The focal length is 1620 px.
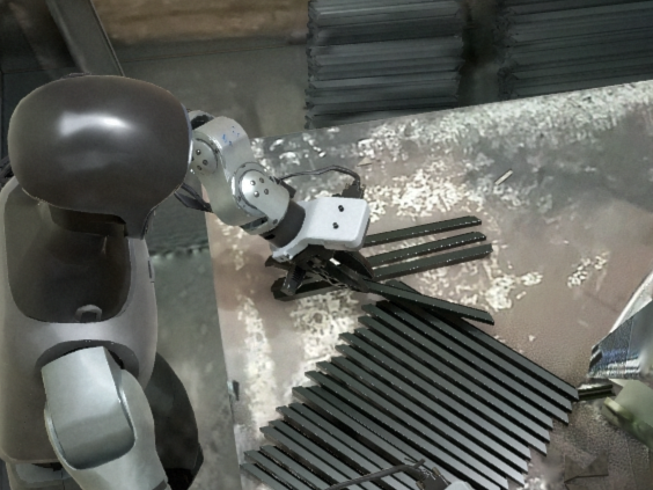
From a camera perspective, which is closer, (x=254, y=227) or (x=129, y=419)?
(x=129, y=419)

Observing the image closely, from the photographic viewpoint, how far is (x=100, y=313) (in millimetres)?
1347

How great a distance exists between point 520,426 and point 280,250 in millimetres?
304

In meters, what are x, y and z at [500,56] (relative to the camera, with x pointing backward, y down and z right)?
(-2.723, -0.316, 0.292)

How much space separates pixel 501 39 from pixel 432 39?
14.5 cm

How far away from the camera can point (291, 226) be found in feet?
5.34

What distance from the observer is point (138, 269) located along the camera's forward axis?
4.615 ft

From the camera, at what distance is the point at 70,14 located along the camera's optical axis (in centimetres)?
241.3

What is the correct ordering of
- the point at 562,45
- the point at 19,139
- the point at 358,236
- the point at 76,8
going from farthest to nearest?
the point at 562,45 → the point at 76,8 → the point at 358,236 → the point at 19,139

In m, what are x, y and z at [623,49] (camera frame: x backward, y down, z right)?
(-2.639, -0.317, 0.481)

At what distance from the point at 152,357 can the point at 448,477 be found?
14.41 inches

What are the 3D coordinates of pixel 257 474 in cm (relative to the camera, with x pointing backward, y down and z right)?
(-163.8, 23.2, -7.0)

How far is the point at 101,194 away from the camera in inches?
48.90

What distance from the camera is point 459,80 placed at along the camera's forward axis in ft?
8.84

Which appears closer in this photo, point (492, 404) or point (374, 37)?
point (492, 404)

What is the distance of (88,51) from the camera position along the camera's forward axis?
98.32 inches

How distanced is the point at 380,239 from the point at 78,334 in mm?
499

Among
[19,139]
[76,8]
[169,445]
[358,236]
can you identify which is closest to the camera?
[19,139]

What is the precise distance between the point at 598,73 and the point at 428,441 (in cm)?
115.7

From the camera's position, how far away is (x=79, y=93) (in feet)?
4.07

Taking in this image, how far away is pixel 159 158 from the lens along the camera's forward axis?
124.5 centimetres

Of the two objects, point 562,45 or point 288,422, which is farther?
point 562,45

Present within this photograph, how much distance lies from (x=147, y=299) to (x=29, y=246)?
0.12m
